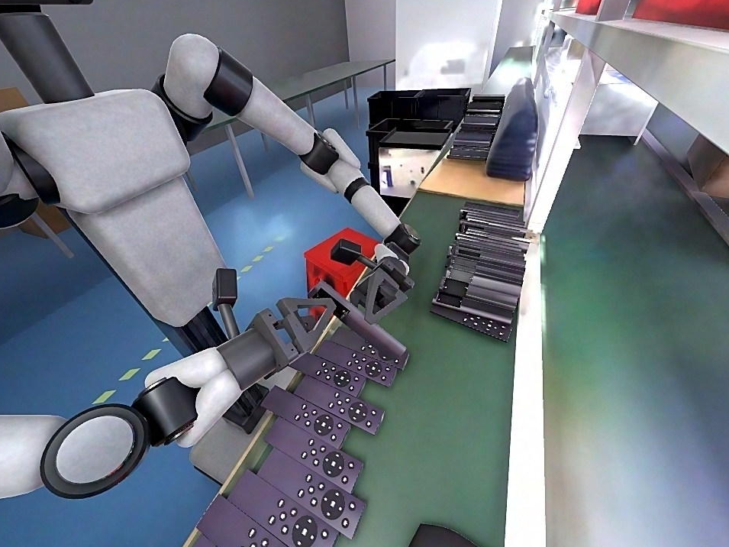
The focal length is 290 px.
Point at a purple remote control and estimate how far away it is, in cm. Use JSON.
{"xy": [308, 454], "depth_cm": 45.6}
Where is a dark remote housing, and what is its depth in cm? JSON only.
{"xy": [368, 334], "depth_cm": 43.1}
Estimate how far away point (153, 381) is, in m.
0.292
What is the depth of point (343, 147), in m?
0.639
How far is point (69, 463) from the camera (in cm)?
21.1
